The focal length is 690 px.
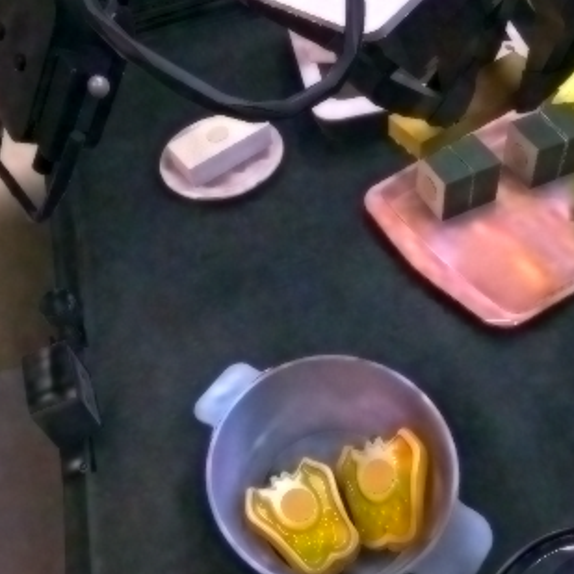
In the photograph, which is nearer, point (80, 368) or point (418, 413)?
point (418, 413)

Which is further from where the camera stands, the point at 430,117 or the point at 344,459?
the point at 344,459

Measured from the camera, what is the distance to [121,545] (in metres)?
0.37

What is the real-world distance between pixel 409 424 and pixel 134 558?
0.538 feet

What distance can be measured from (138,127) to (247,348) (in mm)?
260

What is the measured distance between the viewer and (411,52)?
0.18 meters

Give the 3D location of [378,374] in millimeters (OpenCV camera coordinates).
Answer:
(46, 46, 361)

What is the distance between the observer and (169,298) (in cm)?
47.3

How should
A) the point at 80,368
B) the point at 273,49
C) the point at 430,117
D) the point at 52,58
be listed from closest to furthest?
the point at 52,58 < the point at 430,117 < the point at 80,368 < the point at 273,49

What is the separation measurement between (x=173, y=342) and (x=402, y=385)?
0.17 m

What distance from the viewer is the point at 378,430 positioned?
0.38 meters

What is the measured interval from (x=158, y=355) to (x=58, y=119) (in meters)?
0.28

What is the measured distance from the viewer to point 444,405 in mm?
401

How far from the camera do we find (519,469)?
37.3 centimetres

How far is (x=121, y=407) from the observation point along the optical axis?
0.42 meters

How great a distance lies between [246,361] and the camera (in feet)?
1.43

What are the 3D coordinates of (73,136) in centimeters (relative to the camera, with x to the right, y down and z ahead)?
(-5.9, -4.1, 18.4)
